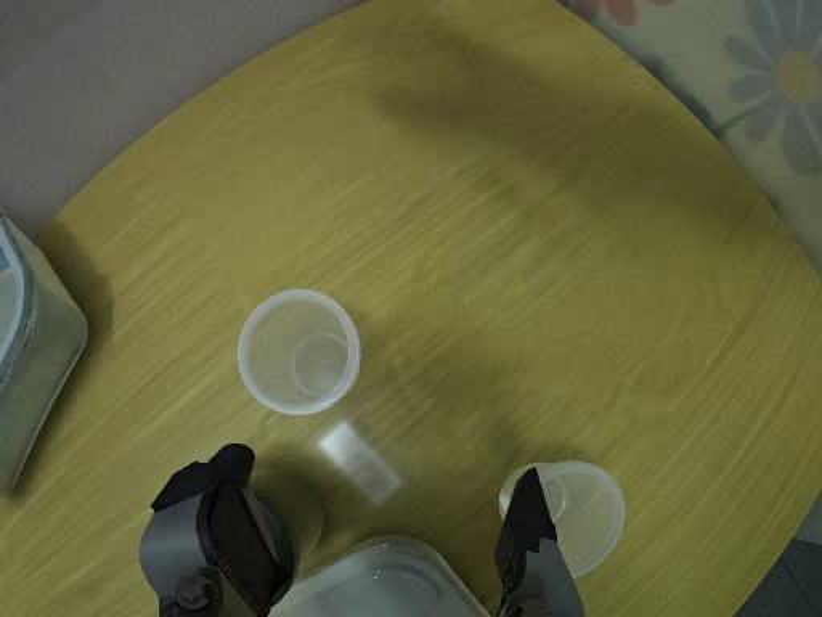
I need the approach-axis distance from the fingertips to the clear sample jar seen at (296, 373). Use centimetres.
5.8 centimetres
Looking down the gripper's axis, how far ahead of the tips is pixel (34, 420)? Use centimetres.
5.8 centimetres
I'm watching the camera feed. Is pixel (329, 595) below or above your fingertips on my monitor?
below
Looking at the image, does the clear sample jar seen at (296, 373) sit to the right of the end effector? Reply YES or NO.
NO
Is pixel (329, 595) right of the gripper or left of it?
left
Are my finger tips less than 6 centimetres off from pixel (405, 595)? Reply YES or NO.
NO
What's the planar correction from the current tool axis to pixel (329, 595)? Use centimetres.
left: 3.7 centimetres, down: 12.3 centimetres
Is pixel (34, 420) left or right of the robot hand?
left
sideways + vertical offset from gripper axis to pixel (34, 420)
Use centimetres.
left: 26.5 centimetres, down: 6.1 centimetres
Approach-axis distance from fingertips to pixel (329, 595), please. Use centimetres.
0.7 centimetres
